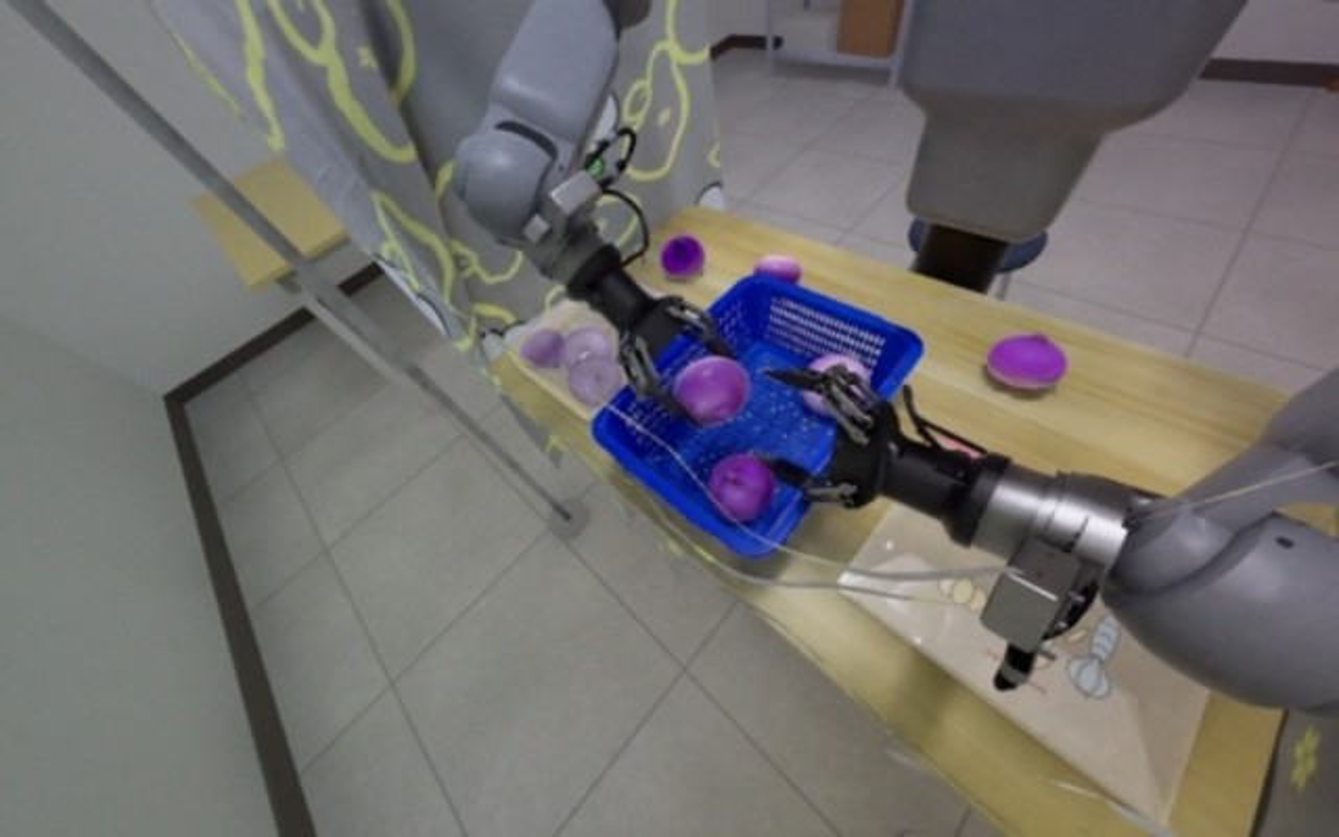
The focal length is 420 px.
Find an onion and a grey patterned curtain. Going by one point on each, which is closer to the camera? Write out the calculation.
Onion: at (706, 381), depth ≈ 41.4 cm
Grey patterned curtain: at (350, 199), depth ≈ 45.6 cm
Compare the depths: 41.4 < 45.6
Closer: onion
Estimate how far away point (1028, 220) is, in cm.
57.0
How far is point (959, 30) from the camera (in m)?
0.47
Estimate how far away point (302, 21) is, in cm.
42.7
